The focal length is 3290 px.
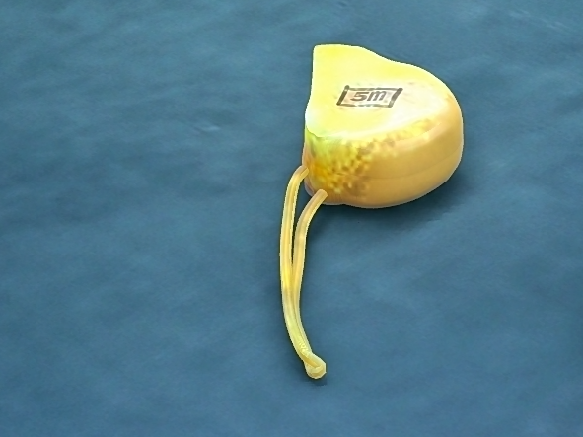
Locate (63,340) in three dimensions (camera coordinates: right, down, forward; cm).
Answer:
(-9.2, 4.9, 133.0)

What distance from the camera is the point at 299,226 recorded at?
4.489 ft

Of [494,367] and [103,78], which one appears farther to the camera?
[103,78]

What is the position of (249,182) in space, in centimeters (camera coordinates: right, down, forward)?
(-1.8, -1.6, 141.4)

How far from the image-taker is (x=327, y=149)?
4.519ft

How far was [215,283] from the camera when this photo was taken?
4.451 ft

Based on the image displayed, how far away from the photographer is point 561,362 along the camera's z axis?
1.303 meters

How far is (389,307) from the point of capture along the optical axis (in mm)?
1338

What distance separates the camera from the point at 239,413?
4.223ft

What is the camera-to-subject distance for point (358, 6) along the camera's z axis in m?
1.525

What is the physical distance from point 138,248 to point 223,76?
0.133 m

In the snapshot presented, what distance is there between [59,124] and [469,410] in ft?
0.892

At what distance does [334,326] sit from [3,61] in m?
0.254

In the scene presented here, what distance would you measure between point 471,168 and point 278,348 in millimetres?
146

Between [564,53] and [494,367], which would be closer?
[494,367]

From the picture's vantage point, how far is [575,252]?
136.2cm

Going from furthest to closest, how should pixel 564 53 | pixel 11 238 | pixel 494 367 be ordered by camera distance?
pixel 564 53 > pixel 11 238 > pixel 494 367
